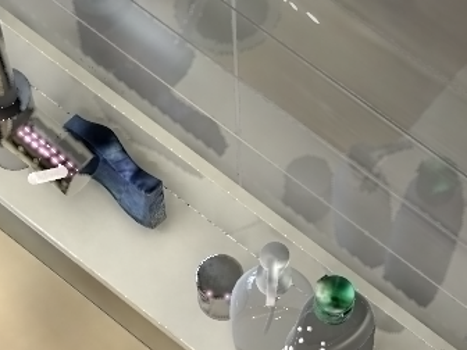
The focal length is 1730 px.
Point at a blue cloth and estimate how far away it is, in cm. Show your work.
Location: (141, 200)
Edge pixels: (68, 120), (165, 217)
Apparent span = sqrt((165 - 68)^2 + (217 - 120)^2) = 137 px
True span ≈ 12.4 cm
Depth = focal length * true span / apparent span = 1730 * 12.4 / 137 = 156.6 cm
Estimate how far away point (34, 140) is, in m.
1.543
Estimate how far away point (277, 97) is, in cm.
127.2
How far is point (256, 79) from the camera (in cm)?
127.3
